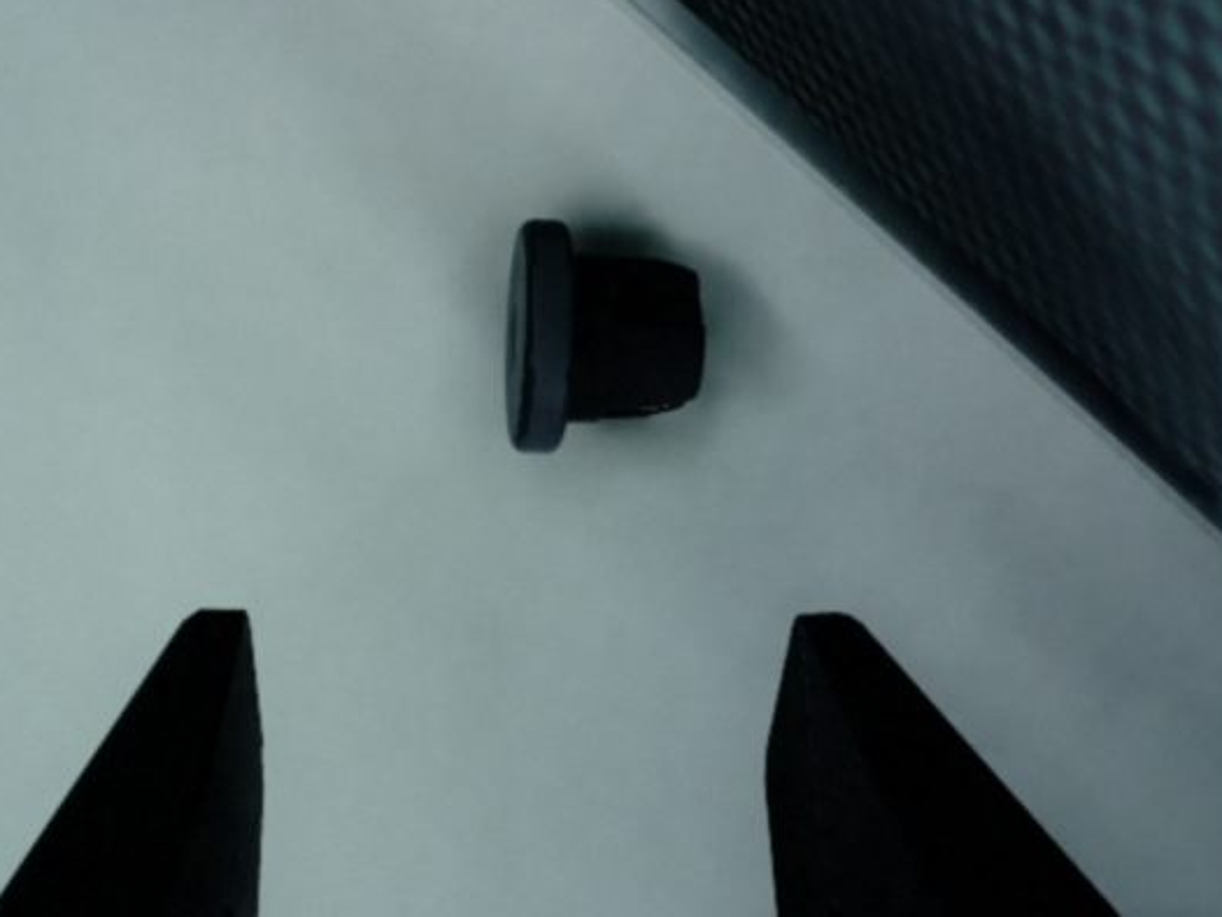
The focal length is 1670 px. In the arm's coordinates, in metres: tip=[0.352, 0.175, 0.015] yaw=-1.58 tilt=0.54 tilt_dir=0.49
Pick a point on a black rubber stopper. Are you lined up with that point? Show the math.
Black rubber stopper: pixel (638, 324)
Where the gripper would land: (660, 441)
Offset right in the image: about 0.000 m
Offset up in the image: about 0.013 m
Image right, in the arm's axes = (cos(yaw), sin(yaw)) = (cos(-1.58), sin(-1.58)) = (-0.009, -1.000)
Image up, in the arm's axes = (-sin(yaw), cos(yaw)) = (1.000, -0.009)
Move = offset right * image right + offset up * image up = 0.000 * (-0.009, -1.000) + 0.013 * (1.000, -0.009) = (0.013, 0.000) m
Target = tip + move = (0.352, 0.175) + (0.013, 0.000) = (0.365, 0.175) m
Distance to move = sqrt(0.013^2 + 0.000^2) = 0.013 m
Lined up (within 0.02 m)? 0.013 < 0.02, so yes
